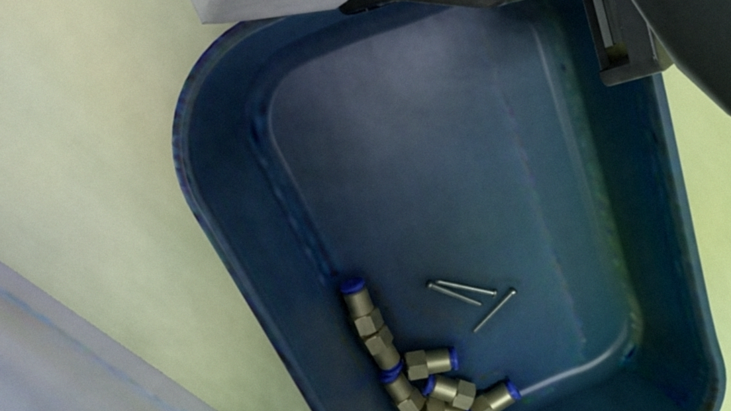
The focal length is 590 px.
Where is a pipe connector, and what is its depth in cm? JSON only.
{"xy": [359, 312], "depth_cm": 29.2}
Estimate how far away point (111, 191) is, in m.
0.274
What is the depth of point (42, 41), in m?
0.248
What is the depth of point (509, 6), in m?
0.257
